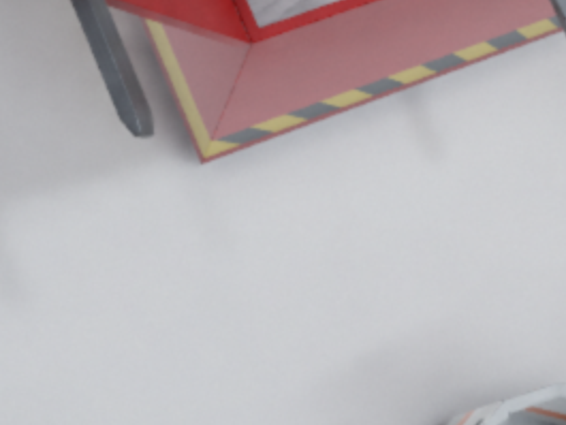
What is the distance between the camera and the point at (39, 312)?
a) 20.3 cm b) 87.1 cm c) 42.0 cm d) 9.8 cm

c)

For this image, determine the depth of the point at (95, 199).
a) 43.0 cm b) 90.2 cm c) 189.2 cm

a)

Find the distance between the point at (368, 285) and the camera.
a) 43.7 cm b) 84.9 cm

a)

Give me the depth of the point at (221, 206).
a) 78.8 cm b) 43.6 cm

b)

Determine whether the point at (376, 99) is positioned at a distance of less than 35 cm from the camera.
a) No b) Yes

a)

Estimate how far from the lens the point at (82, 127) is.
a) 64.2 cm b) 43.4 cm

b)

